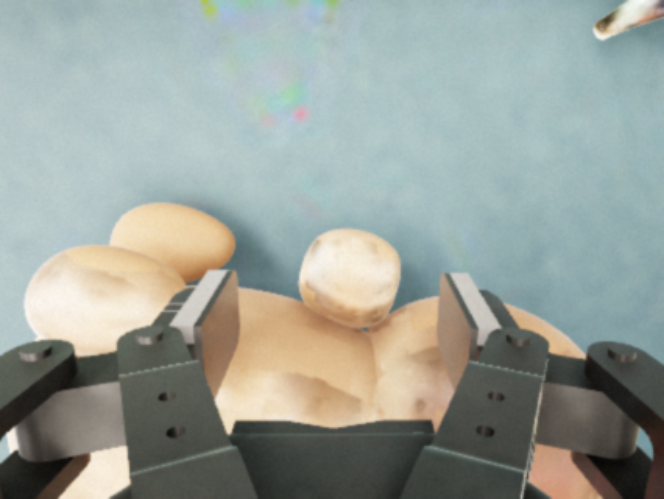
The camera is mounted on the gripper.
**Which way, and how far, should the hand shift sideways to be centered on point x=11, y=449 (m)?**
left: 0.101 metres

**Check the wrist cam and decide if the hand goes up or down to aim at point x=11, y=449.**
down

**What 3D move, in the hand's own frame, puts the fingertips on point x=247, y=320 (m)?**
left: 0.028 metres; down: 0.010 metres; forward: 0.014 metres

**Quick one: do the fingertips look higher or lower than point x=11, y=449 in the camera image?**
higher

